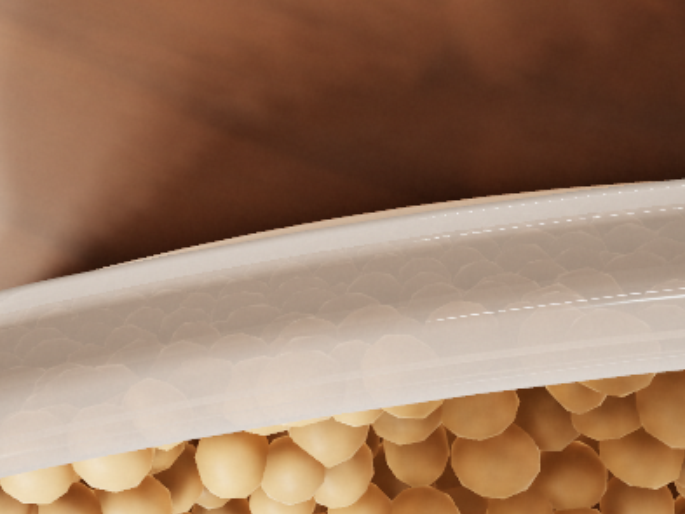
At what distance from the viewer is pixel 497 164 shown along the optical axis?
15.3cm

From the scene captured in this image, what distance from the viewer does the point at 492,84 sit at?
149 mm

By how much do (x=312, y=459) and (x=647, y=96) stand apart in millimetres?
69

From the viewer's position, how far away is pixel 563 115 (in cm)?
15.1

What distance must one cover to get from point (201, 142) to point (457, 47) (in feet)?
0.112

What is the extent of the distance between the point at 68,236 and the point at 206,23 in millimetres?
34

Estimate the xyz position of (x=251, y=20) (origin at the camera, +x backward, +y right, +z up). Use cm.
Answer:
(-14.5, -1.1, 2.9)

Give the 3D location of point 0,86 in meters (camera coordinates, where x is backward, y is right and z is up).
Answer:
(-0.147, -0.043, 0.021)

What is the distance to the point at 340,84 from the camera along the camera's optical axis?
0.148m

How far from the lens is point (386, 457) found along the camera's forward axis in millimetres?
118

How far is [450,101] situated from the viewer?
0.491 ft

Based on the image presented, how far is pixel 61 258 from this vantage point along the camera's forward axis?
0.155 m

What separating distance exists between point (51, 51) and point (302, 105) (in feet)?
0.105

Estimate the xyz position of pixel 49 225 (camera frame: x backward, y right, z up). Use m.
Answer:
(-0.154, -0.038, 0.004)

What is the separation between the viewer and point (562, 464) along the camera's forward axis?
0.118 m

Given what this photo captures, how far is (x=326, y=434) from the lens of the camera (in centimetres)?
11.0
